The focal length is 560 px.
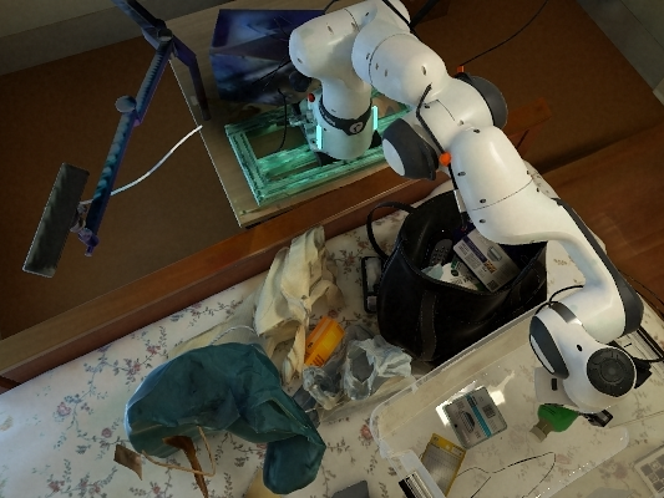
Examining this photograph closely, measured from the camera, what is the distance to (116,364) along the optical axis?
1275mm

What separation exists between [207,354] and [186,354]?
37mm

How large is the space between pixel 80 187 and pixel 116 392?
1.908 feet

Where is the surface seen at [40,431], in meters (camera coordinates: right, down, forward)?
(-0.624, 0.391, 1.211)

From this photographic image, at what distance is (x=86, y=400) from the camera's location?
4.071ft

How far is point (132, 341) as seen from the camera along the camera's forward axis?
1.300m

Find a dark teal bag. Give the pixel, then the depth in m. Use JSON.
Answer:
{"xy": [246, 381], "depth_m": 1.014}

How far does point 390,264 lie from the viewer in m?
1.151

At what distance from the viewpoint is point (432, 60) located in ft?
2.941

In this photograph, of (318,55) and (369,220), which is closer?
(318,55)

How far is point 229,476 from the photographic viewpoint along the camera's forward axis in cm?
118.9

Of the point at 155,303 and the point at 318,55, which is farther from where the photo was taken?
the point at 155,303

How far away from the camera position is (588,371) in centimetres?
82.9

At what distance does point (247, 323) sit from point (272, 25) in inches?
29.39

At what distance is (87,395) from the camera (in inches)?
49.02

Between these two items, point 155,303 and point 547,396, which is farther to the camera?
point 155,303

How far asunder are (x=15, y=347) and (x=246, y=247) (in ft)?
1.681

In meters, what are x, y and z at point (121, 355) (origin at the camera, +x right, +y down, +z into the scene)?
(-0.479, 0.242, 1.285)
